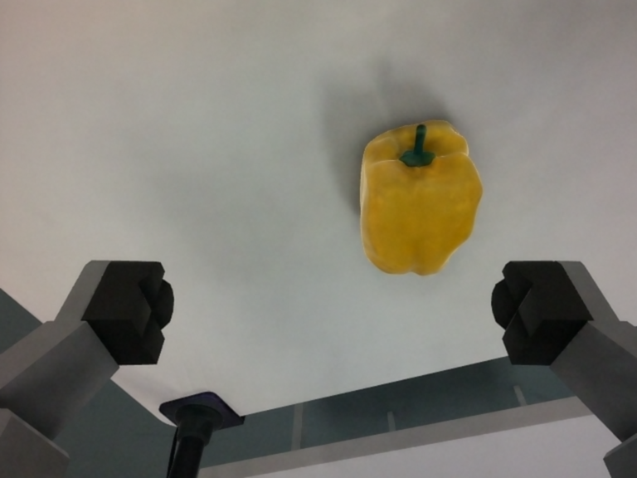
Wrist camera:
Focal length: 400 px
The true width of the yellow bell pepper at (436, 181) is 6.5 cm.
